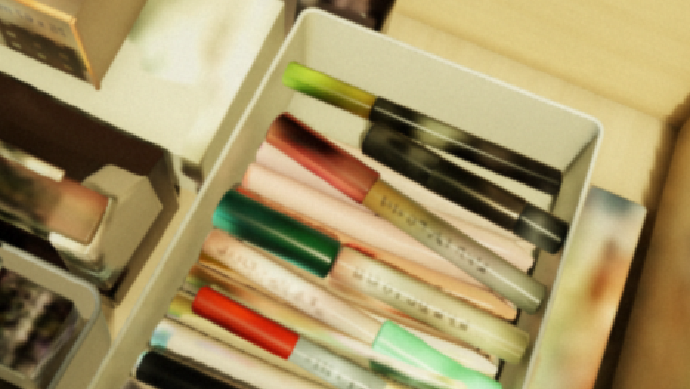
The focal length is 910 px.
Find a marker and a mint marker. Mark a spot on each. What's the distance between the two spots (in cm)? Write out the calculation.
Marker: at (302, 241), depth ≈ 36.6 cm
Mint marker: at (414, 351), depth ≈ 36.6 cm
Gap in the image plane ≈ 6.3 cm
Depth gap = 36.6 − 36.6 = 0.0 cm
Straight-line distance = √(gap in the image plane² + depth gap²) = √(6.3² + 0.0²) = 6.3 cm
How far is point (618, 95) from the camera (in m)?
0.48
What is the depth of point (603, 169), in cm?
46.2
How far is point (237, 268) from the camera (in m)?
0.38
